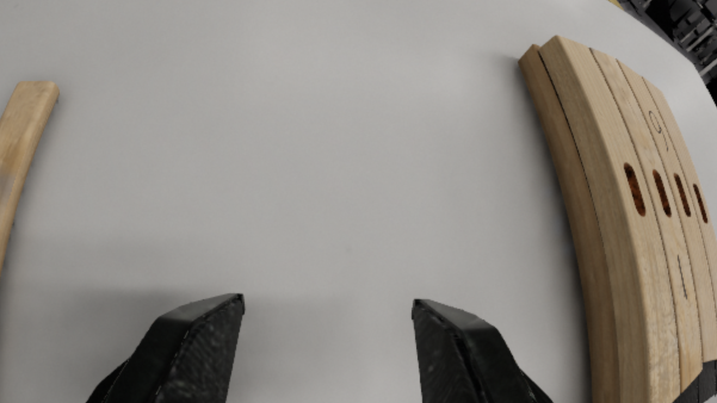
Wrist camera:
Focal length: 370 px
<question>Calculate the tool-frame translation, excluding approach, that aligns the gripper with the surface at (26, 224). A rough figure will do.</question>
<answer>12 cm to the left and 1 cm up to line up with the surface at (26, 224).</answer>
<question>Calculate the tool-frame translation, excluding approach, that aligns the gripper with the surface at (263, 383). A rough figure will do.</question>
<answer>2 cm to the left and 4 cm down to line up with the surface at (263, 383).</answer>
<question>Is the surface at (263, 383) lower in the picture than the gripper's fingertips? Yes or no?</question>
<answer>Yes.</answer>
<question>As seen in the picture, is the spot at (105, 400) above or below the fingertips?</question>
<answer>The spot at (105, 400) appears below the fingertips in the picture.</answer>
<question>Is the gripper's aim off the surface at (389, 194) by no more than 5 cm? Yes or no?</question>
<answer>yes</answer>
